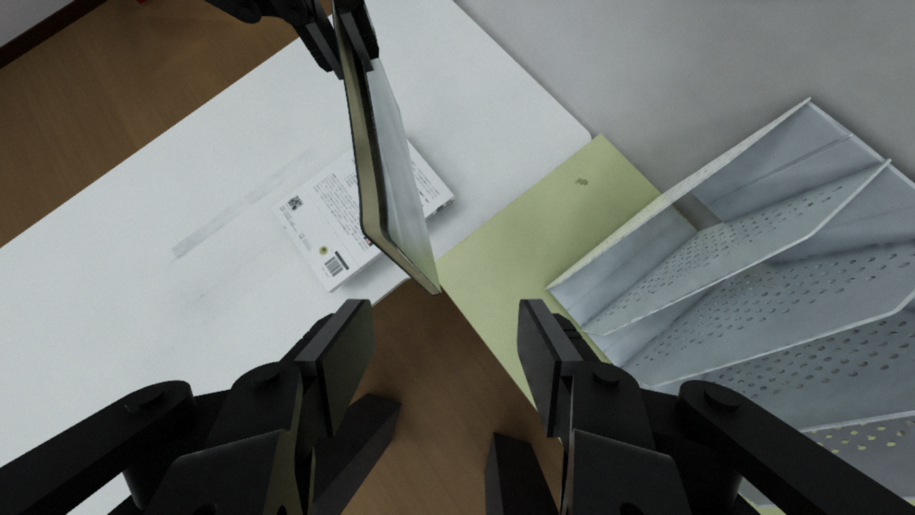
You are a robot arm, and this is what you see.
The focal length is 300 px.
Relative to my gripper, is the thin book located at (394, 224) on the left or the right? Left.
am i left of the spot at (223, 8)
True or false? False.
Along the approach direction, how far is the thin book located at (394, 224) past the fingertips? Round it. About 5 cm, forward only.
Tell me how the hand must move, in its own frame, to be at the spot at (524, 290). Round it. The hand-frame displacement from the fingertips to the spot at (524, 290) is 11 cm to the right, 14 cm down and 37 cm forward.
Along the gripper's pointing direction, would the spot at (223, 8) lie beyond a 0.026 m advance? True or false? True.
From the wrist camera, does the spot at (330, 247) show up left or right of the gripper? Hmm, left.
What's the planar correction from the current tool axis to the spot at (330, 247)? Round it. It's 20 cm to the left and 7 cm down.
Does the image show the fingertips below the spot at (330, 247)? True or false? True.
